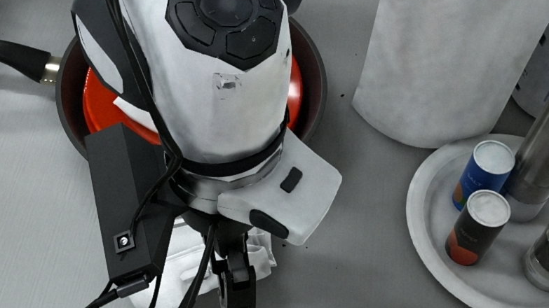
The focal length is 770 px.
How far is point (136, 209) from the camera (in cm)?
56.8
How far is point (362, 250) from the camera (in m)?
0.822
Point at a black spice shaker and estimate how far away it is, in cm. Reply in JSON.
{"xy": [475, 217], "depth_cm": 73.9}
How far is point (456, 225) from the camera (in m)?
0.781
